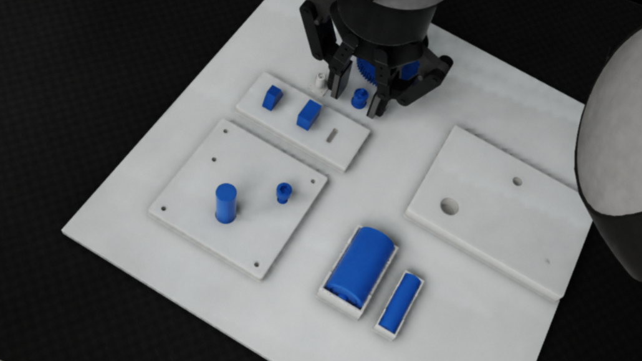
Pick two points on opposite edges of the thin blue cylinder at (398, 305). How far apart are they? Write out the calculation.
Actual size ≈ 5.0 cm
Opposite edges: (386, 329), (414, 275)
Size in the image = √((414 - 386)² + (329 - 275)²) = 61 px
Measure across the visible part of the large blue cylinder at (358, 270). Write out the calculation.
Actual size ≈ 6.2 cm
Opposite edges: (342, 298), (381, 232)
Size in the image = √((381 - 342)² + (298 - 232)²) = 77 px
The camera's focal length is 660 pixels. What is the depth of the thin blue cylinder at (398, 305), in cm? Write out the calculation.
Depth = focal length · actual size / size in the image = 660 · 5.0 / 61 = 54.1 cm
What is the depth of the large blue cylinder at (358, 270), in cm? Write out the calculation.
Depth = focal length · actual size / size in the image = 660 · 6.2 / 77 = 53.1 cm
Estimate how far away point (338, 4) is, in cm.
50.0
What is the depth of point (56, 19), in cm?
63.2
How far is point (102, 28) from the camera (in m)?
0.636
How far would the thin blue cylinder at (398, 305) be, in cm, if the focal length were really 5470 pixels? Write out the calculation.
Depth = focal length · actual size / size in the image = 5470 · 5.0 / 61 = 448.4 cm
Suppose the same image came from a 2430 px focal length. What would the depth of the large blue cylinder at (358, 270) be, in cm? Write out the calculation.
Depth = focal length · actual size / size in the image = 2430 · 6.2 / 77 = 195.7 cm
